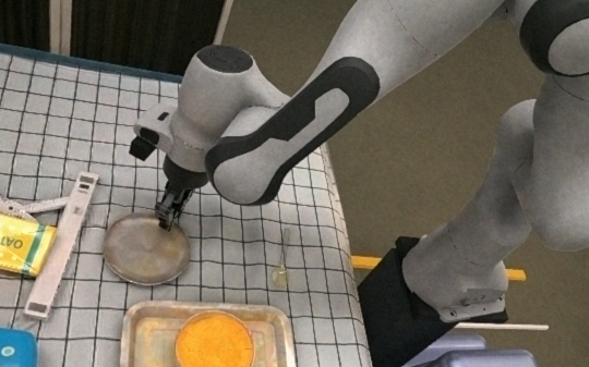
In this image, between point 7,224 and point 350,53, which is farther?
point 7,224

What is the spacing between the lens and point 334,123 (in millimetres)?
618

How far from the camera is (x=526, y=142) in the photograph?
2.654ft

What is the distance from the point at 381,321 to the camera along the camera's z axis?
3.601ft

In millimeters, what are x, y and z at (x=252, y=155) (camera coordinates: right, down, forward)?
(-48, -33, 656)

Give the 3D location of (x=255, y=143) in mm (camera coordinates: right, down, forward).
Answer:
(-44, -46, 650)

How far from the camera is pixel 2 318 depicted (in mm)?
778

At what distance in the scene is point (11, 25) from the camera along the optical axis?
1231mm

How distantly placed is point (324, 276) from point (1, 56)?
72.0 cm

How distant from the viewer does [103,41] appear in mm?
1468

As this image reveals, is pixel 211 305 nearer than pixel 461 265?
Yes

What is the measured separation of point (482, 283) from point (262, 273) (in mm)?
393

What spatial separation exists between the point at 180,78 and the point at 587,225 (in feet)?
2.728

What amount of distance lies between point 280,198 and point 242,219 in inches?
3.73

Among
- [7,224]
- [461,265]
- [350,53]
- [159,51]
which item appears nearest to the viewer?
[350,53]

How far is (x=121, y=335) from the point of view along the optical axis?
79.5 centimetres

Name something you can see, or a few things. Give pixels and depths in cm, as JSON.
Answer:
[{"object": "round plate", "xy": [154, 244], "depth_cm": 92.3}, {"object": "white folding stand", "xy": [61, 248], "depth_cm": 85.1}]

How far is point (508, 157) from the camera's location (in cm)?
83.4
